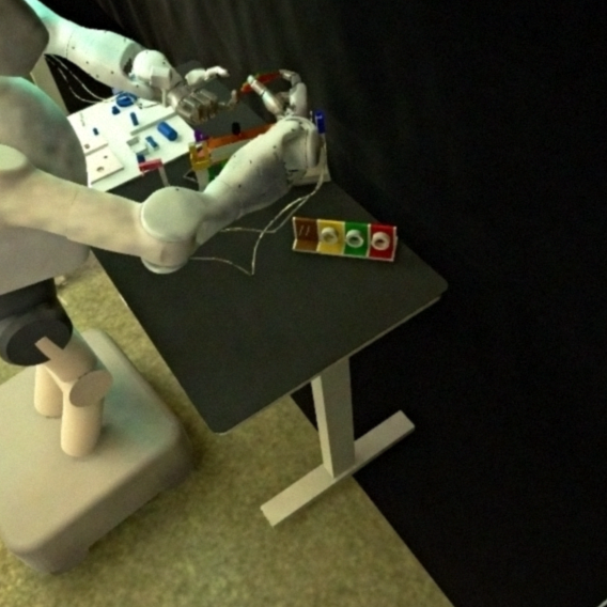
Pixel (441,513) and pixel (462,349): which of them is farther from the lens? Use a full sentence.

Given pixel (441,513) and pixel (462,349), the farther one from the lens is pixel (462,349).

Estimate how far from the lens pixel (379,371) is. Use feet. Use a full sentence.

From the lens, pixel (379,371) is about 7.2 feet away.

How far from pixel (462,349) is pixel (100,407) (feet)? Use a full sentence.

Pixel (462,349) lies at a distance from pixel (100,407) of about 3.8 feet.

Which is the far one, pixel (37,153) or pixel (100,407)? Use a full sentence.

When pixel (37,153) and pixel (100,407) are compared by camera distance, the farther is pixel (100,407).

